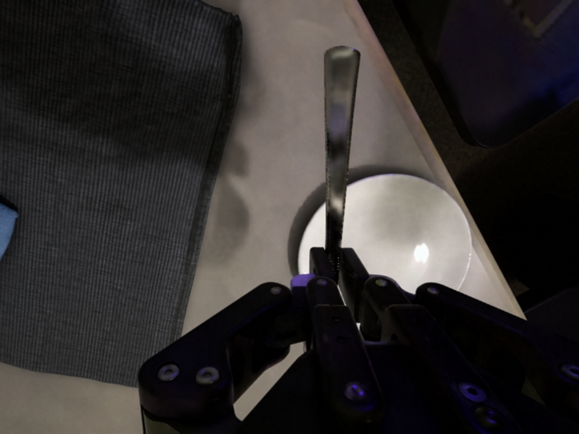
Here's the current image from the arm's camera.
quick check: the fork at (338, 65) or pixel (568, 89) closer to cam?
The fork at (338, 65) is closest.
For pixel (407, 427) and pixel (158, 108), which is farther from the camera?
Pixel (158, 108), by depth.
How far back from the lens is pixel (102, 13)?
Roughly 20.2 cm from the viewpoint.
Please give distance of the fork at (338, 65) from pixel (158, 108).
~14.1 cm
